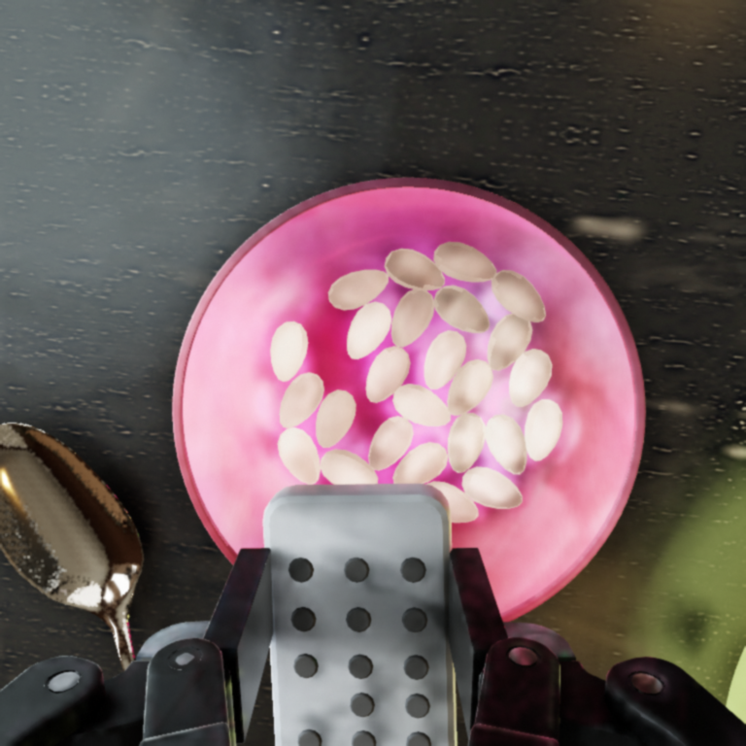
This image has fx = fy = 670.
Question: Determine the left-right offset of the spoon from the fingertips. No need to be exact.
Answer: left: 9 cm

